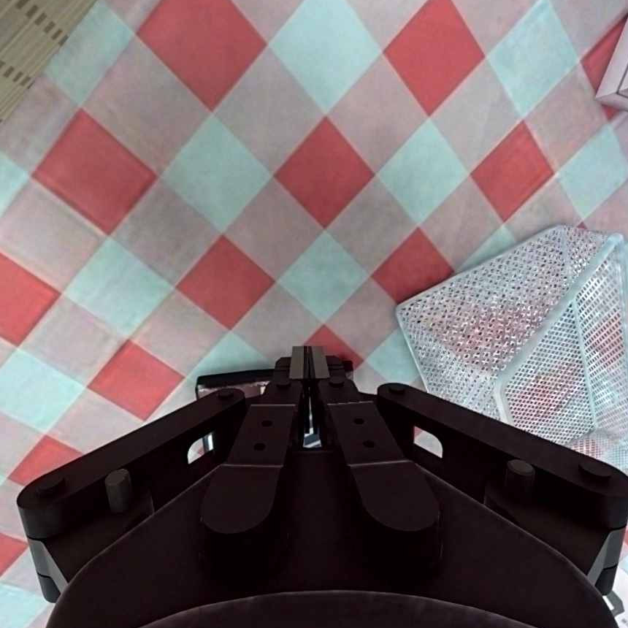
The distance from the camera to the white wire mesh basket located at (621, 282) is 21 centimetres.
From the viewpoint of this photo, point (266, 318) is 21 centimetres away.
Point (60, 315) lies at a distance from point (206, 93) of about 14 centimetres.
